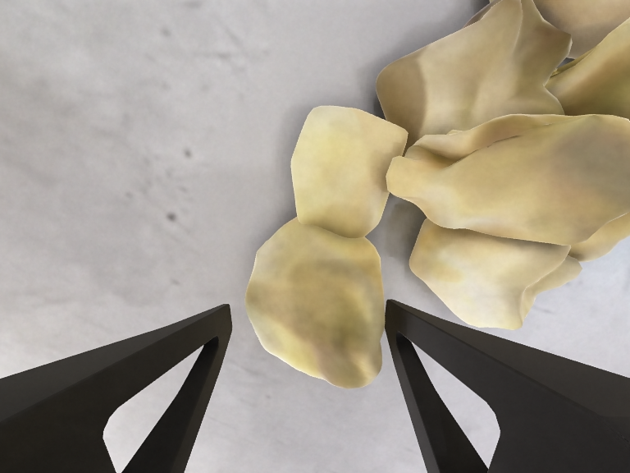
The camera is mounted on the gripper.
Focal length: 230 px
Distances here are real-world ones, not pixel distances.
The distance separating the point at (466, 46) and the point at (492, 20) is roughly 0.8 cm.
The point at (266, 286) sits 9.3 cm from the camera.
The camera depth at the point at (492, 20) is 6.9 cm.
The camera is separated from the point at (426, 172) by 6.7 cm.
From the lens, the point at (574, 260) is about 9.7 cm away.
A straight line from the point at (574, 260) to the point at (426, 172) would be 8.7 cm long.
